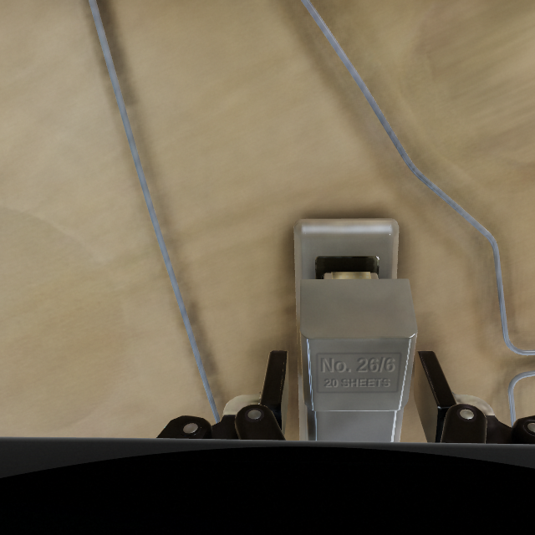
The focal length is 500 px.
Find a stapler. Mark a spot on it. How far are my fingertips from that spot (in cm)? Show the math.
Where the fingertips would meet: at (350, 366), depth: about 20.1 cm
Stapler: at (379, 331), depth: about 13.7 cm
Ahead = object depth - fingertip depth = 13.7 - 20.1 = -6.4 cm
Right of the fingertips: about 0.4 cm
Down from the fingertips: about -2.2 cm
Distance = sqrt(ahead^2 + right^2 + down^2) = sqrt((-6.4)^2 + 0.4^2 + (-2.2)^2) = 6.8 cm
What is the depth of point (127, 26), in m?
0.166
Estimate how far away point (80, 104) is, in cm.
17.4
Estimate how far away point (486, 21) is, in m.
0.166
